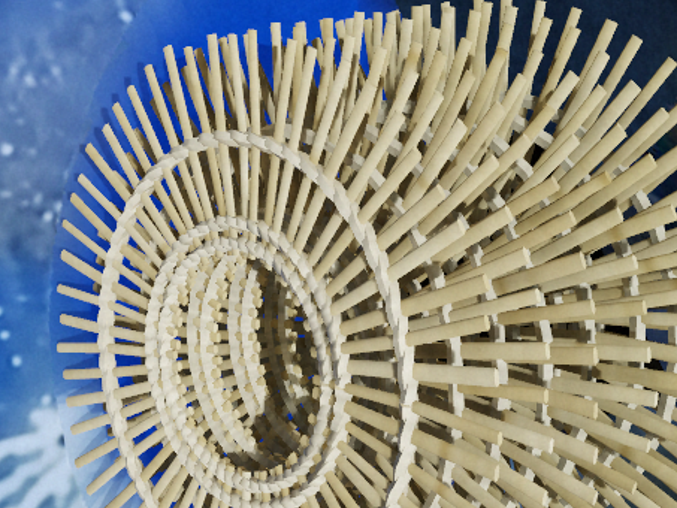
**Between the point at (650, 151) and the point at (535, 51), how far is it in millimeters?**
175

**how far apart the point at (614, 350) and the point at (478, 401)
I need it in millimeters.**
51

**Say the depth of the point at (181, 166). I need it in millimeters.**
378

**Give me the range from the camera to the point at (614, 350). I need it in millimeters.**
289

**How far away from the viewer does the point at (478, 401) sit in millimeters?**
314

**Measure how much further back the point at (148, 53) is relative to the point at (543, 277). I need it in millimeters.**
180

